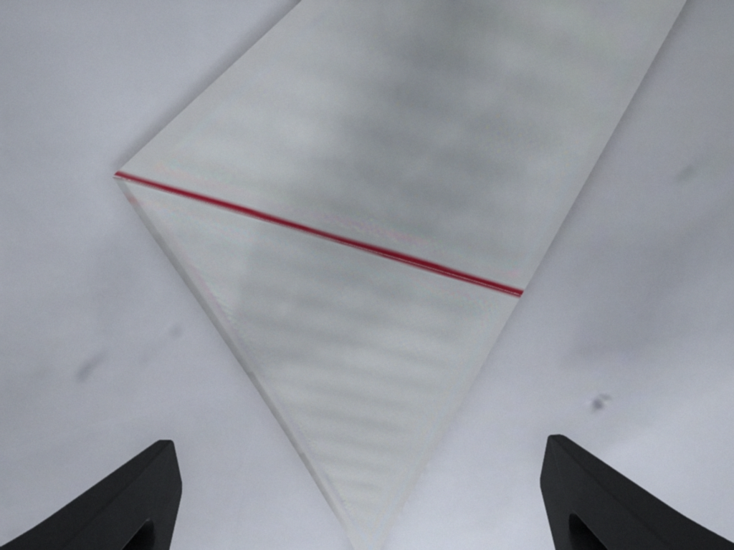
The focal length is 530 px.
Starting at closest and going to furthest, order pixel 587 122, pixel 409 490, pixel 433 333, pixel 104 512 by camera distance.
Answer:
pixel 104 512
pixel 587 122
pixel 433 333
pixel 409 490

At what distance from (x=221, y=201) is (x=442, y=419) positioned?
3.10 inches

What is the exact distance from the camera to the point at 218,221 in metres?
0.107

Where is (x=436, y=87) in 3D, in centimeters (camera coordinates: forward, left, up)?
(9.5, -1.2, 3.4)

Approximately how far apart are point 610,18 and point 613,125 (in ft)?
0.061

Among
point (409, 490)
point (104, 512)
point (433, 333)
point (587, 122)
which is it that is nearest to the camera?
point (104, 512)

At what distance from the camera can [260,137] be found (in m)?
0.099

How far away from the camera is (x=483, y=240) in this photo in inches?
4.37

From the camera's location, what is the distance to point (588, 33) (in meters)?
0.091

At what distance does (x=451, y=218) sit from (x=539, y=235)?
0.063 feet

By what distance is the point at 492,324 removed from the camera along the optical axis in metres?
0.122

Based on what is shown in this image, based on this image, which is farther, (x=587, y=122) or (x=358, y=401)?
(x=358, y=401)

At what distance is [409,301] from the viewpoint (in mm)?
118

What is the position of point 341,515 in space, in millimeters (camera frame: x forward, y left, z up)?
(157, 8, -72)

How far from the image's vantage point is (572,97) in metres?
0.096

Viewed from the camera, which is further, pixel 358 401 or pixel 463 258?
pixel 358 401

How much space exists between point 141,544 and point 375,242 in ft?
0.235

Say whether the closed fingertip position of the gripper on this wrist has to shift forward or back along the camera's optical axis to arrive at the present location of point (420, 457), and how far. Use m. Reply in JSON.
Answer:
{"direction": "forward", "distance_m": 0.036}

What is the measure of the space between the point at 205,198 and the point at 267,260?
1.8cm

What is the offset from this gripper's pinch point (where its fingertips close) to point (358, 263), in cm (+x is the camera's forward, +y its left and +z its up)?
(0.4, 0.1, 4.1)

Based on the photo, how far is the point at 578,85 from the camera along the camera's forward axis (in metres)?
0.095

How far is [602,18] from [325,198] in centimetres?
5.8

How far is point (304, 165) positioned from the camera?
0.102m

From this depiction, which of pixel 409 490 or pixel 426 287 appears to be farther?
pixel 409 490

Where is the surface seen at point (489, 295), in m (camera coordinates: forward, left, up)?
(0.118, -0.027, -0.005)

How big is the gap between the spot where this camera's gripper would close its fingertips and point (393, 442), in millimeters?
34

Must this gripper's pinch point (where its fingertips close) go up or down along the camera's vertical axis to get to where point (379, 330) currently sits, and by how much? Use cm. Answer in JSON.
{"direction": "up", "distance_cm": 2.6}
